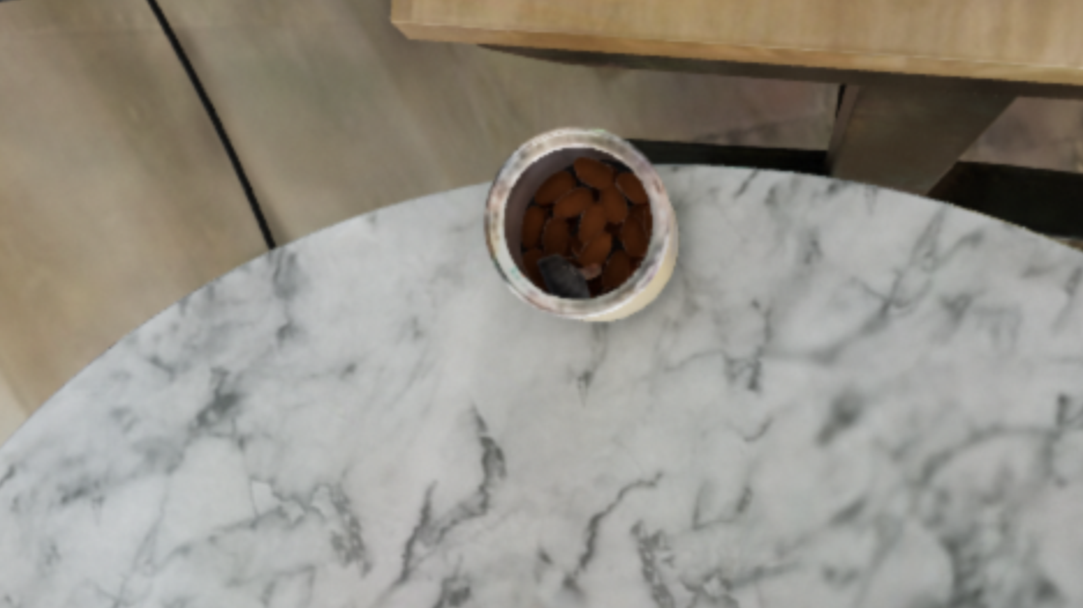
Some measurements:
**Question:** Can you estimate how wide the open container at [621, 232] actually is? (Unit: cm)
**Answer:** 8.9cm

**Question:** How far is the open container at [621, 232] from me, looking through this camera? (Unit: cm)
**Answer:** Somewhere near 48.8cm.

